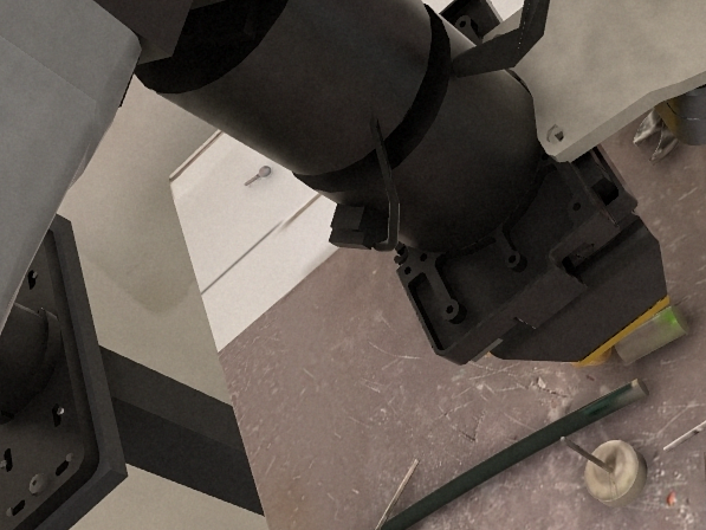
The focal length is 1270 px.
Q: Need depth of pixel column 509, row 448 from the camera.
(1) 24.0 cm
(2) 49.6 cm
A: 2
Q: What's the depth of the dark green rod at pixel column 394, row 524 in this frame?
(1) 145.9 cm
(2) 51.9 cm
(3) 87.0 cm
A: 2
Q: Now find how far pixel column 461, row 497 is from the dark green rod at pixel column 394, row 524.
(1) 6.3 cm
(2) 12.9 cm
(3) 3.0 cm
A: 3
